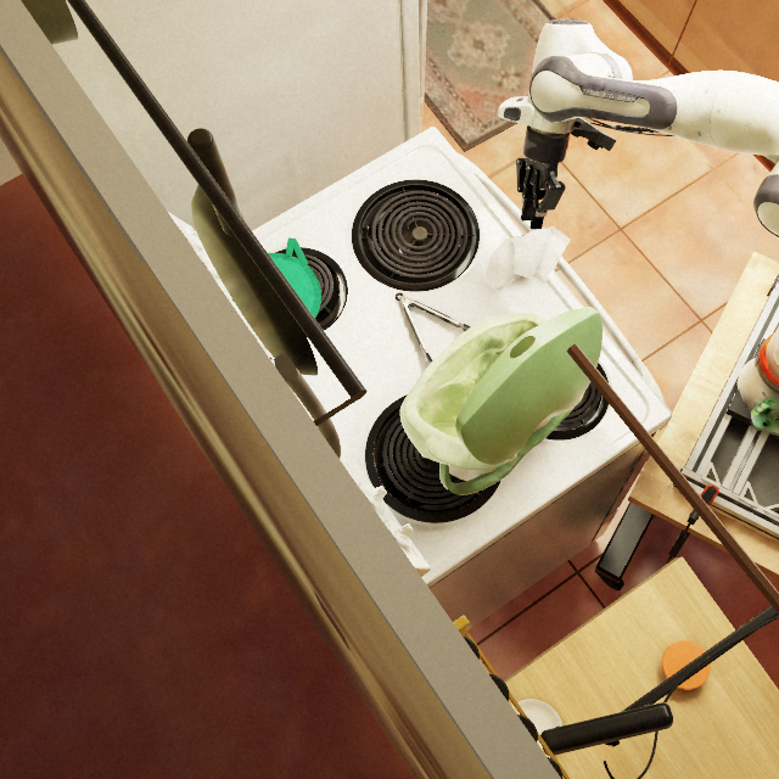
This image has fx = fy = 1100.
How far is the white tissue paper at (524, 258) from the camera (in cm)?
211.3
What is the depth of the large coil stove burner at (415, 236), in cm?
223.5
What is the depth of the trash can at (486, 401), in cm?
171.2
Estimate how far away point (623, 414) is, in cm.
64.9
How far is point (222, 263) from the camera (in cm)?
113.1
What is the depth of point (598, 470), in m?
1.972
